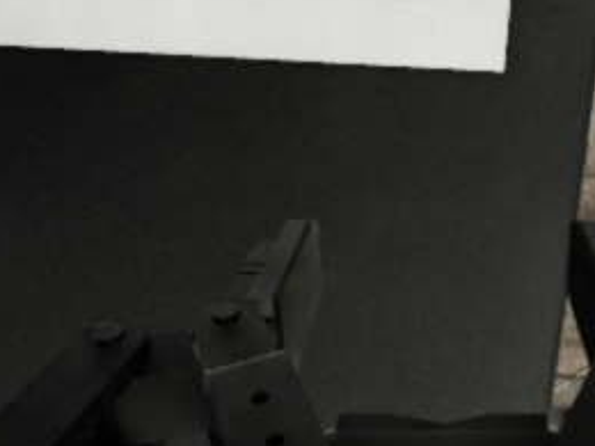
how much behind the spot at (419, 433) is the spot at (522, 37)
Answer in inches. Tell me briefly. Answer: The range offset of the spot at (522, 37) beyond the spot at (419, 433) is 11.5 inches.
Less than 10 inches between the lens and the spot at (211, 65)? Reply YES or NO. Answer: NO
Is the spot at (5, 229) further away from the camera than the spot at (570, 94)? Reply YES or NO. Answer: YES
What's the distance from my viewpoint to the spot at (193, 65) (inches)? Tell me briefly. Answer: The distance between the lens and the spot at (193, 65) is 17.3 inches.
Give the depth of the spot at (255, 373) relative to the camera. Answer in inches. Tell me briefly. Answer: The estimated depth of the spot at (255, 373) from the camera is 4.2 inches.
